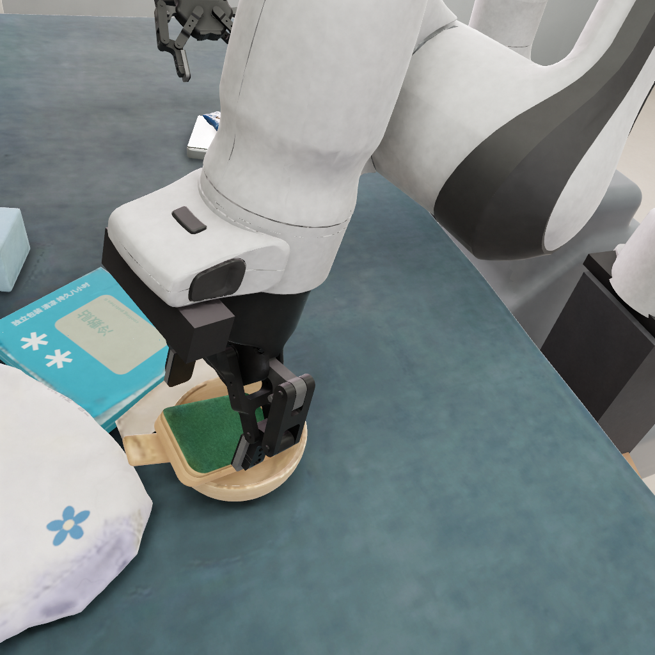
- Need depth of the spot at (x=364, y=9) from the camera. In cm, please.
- 24.7 centimetres
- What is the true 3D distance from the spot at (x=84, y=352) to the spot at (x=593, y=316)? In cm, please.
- 63.3 centimetres
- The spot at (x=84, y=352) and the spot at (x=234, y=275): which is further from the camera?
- the spot at (x=84, y=352)
